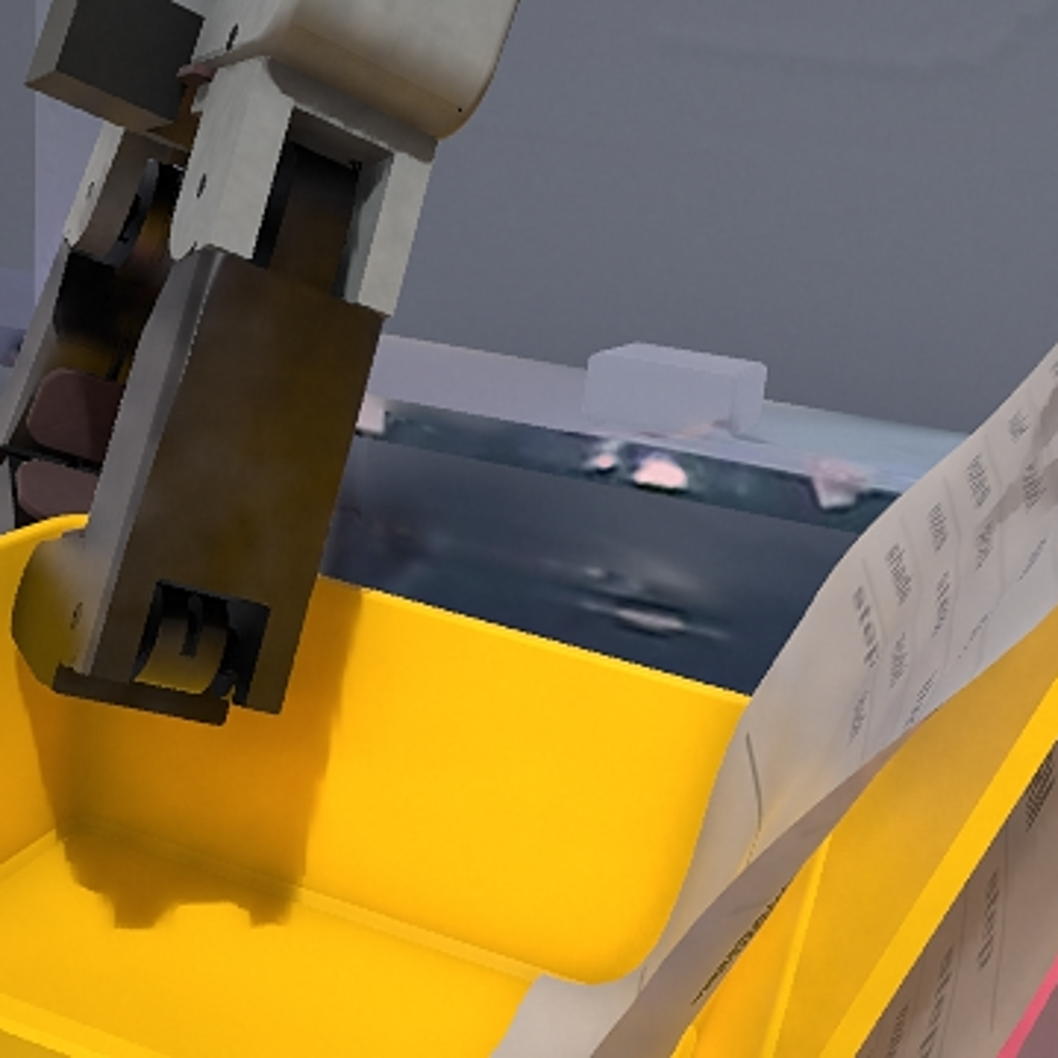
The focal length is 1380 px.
Q1. Before I go further, how long is the pale grey box near (668, 398)?
A1. 0.2 meters

